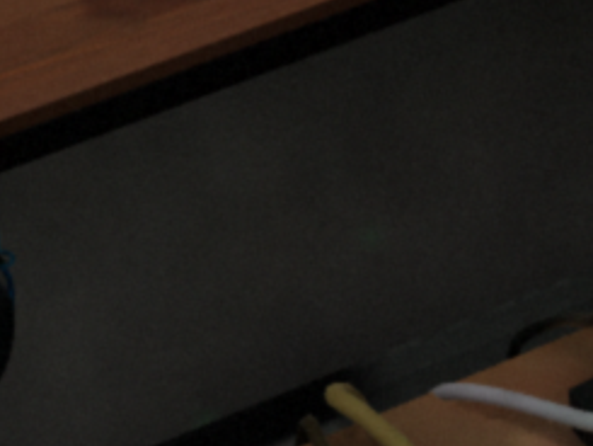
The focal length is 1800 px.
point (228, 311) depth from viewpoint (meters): 1.60
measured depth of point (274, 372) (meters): 1.66
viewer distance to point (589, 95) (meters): 1.61
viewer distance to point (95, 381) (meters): 1.59
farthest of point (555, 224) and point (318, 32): point (555, 224)
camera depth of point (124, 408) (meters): 1.62
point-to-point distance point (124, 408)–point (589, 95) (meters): 0.50
